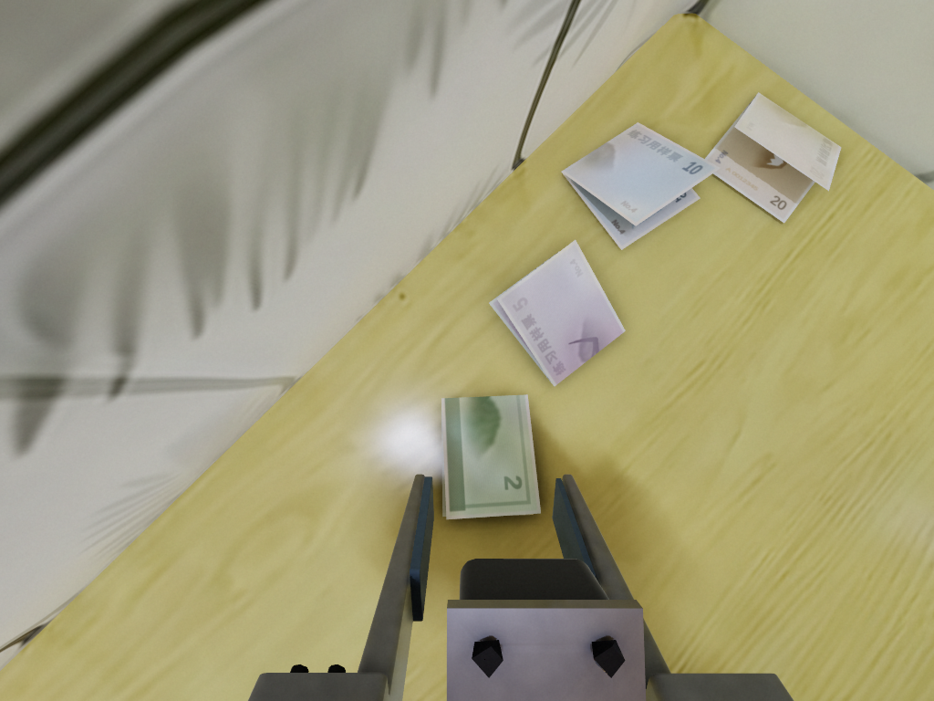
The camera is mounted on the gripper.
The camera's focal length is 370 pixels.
tool tip to the purple folded banknote at pixel column 568, row 306, in tool frame

Right by 0.050 m, up by 0.058 m, forward by 0.095 m.

What is the Euclidean distance from the gripper fingertips to the beige folded banknote at pixel column 765, row 170?

Roughly 0.282 m.

Tell me whether the light blue folded banknote at pixel column 633, row 163 sits left of the fingers.

No.

Gripper needs to go left or right to reach the spot at column 260, row 468?

Left.

Going 0.07 m along the direction the fingers point: short of the light blue folded banknote at pixel column 633, row 163 still?

Yes.

what's the in-plane offset to the spot at column 476, row 207 from the tool tip's line

Left by 0.004 m, up by 0.114 m.

What forward distance along the gripper's axis separates the fingertips from the spot at column 260, row 468?

Roughly 0.065 m.

how much left or right till im lined up with the spot at column 522, row 414

Right by 0.023 m.

